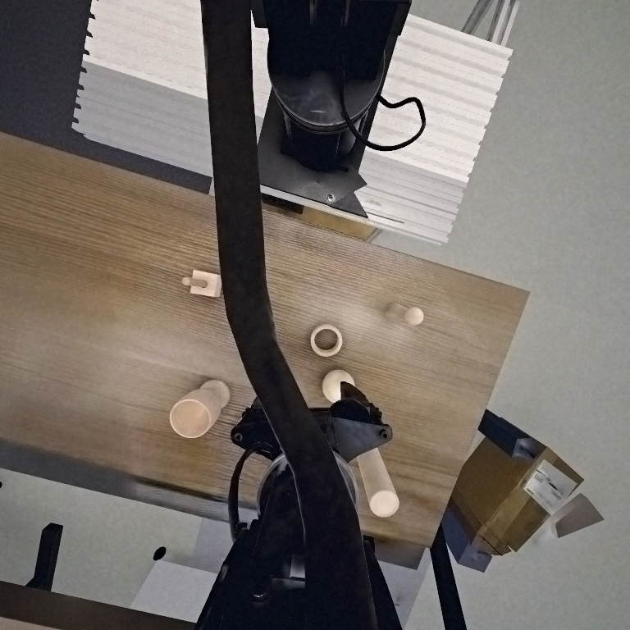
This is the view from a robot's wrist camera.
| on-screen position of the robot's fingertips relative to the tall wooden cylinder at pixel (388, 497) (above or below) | above |
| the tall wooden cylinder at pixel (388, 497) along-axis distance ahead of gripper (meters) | 0.01 |
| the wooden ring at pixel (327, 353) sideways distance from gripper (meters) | right by 0.02 |
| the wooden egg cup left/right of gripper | left |
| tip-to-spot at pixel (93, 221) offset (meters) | left by 0.28 / up by 0.20 / forward by 0.06 |
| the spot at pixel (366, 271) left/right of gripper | right |
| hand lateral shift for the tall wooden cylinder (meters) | right by 0.07 |
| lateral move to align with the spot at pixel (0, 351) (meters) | left by 0.42 |
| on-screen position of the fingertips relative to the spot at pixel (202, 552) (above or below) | above |
